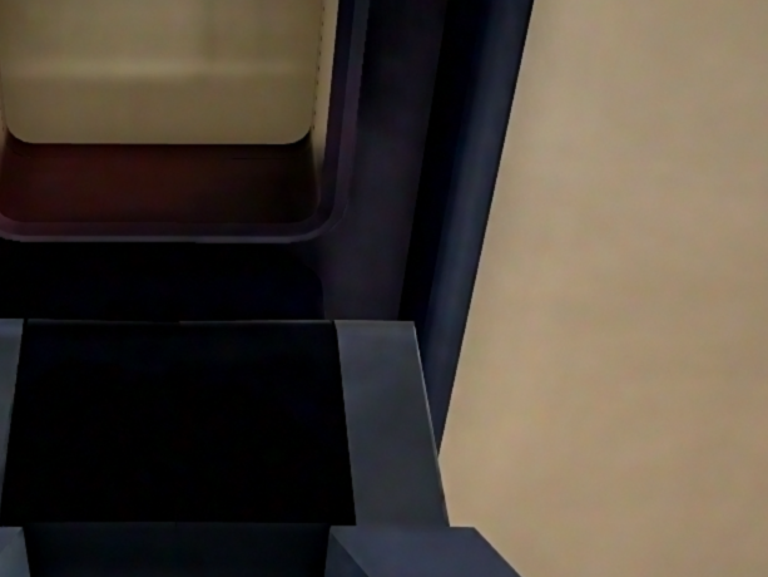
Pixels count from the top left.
[request] From the wrist camera, does point x=665, y=65 show up left or right of the gripper? Use a full sentence.
[reply] In the photo, point x=665, y=65 is found to the right of the gripper.
[request] Determine the axial distance between the fingertips and point x=665, y=65. Use a full sentence.
[reply] Counting only the direction the gripper points, point x=665, y=65 is ahead of the jaw tips by 0.9 inches.
[request] Are my finger tips less than 1.6 inches off from point x=744, y=388? (yes/no)
[reply] No
